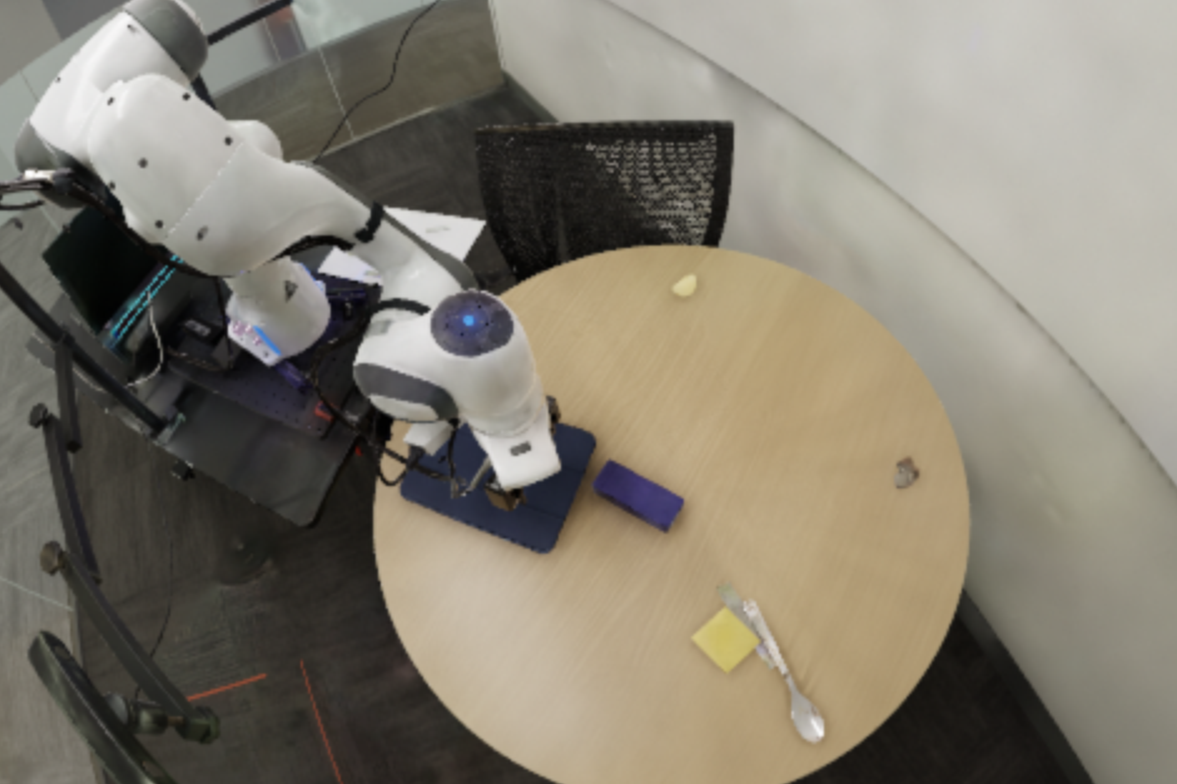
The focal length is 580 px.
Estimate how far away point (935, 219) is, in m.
0.864
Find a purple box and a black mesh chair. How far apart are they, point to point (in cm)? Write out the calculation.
Purple box: at (619, 494), depth ≈ 76.3 cm
Black mesh chair: at (494, 179), depth ≈ 105.7 cm
Difference across the image ≈ 54.3 cm
Depth difference = 105.7 - 76.3 = 29.4 cm
Straight-line distance = sqrt(difference across the image^2 + depth difference^2) = sqrt(54.3^2 + 29.4^2) = 61.7 cm
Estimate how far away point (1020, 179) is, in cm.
66.3
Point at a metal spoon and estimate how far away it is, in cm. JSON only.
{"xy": [815, 725], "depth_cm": 55.4}
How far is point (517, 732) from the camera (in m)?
0.596
